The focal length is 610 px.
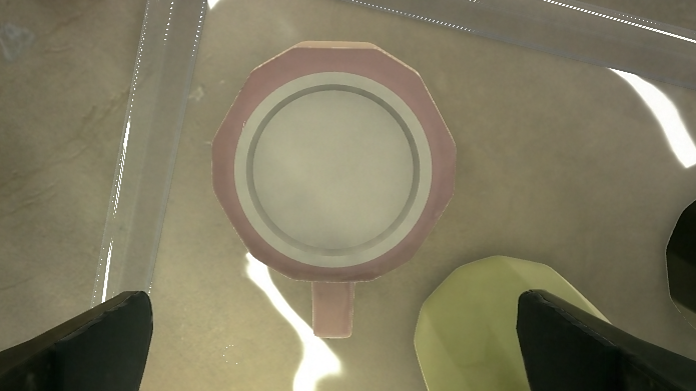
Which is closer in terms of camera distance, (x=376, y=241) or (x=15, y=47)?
(x=376, y=241)

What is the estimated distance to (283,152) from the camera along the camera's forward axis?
167 mm

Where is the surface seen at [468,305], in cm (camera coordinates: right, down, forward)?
(4.9, 4.5, 24.9)

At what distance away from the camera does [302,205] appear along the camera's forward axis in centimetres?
16.9

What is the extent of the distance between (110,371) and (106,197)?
179 mm

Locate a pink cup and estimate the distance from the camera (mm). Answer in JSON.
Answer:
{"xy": [326, 134], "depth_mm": 166}

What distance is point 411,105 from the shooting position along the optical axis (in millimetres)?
163

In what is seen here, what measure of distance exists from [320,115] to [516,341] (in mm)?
107

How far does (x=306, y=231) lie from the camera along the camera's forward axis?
17.0 centimetres

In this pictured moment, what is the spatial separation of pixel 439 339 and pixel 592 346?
147mm

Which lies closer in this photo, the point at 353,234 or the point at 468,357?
the point at 353,234

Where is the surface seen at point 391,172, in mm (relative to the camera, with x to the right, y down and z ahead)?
(12, -6, 168)

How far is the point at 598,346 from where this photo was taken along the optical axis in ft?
0.341

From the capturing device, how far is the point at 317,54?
0.539 feet

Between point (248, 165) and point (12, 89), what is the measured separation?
17.3cm

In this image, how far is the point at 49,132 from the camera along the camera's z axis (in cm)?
28.0

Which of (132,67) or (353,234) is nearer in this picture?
(353,234)

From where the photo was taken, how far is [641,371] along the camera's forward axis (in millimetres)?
93
